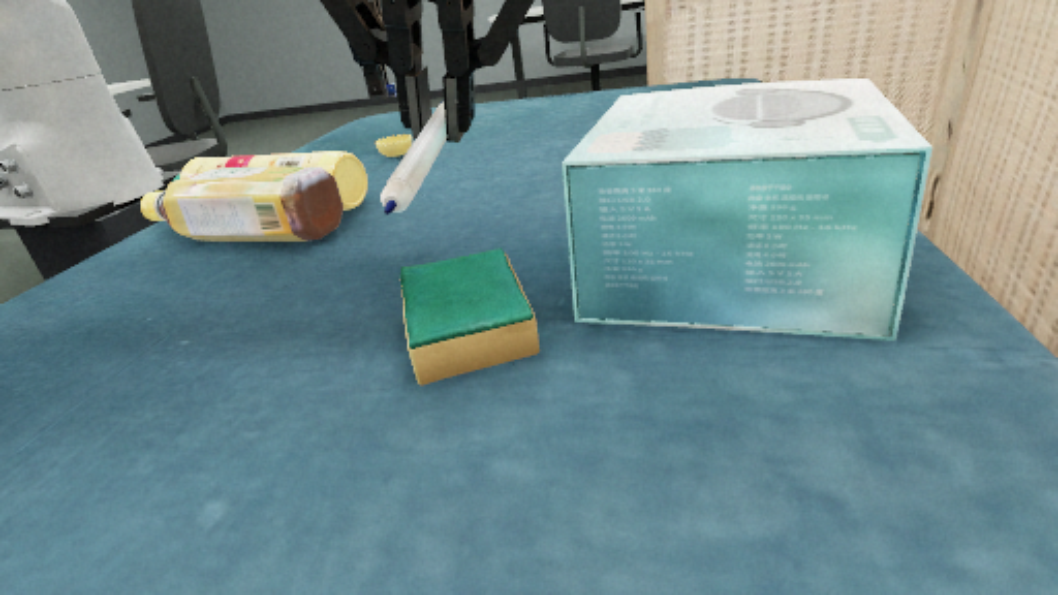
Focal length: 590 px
> Give your best guess for how wide the corn tea bottle at pixel [240, 199] is.
A: 3 centimeters
B: 12 centimeters
C: 7 centimeters
C
> How far off is the corn tea bottle at pixel [240, 199] from whoever took this picture?
A: 49 centimeters
B: 32 centimeters
C: 21 centimeters
A
